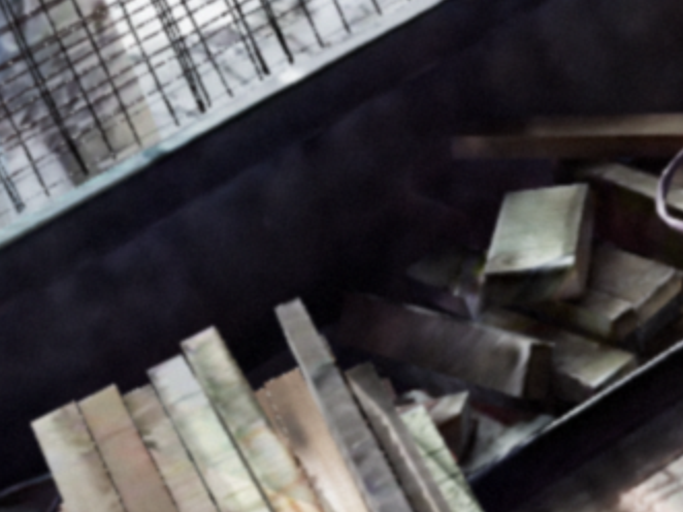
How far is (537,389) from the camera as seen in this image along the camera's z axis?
1.558m

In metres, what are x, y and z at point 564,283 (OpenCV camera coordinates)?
(0.173, 0.022, 1.595)

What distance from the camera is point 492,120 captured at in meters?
1.767

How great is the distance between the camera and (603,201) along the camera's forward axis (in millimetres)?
1705

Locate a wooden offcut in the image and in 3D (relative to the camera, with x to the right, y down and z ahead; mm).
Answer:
[624,279], at (222, 19, 1606)

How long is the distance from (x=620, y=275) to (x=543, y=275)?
0.065 meters

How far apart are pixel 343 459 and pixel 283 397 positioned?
0.205ft

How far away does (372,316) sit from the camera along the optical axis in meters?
1.705

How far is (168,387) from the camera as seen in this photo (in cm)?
140.0

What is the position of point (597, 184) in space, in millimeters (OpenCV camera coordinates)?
(213, -59, 1703)

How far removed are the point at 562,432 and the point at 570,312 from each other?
13.0cm

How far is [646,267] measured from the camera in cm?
160.9

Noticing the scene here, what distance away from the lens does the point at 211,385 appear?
1.387 m

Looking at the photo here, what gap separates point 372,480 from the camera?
1.283 meters
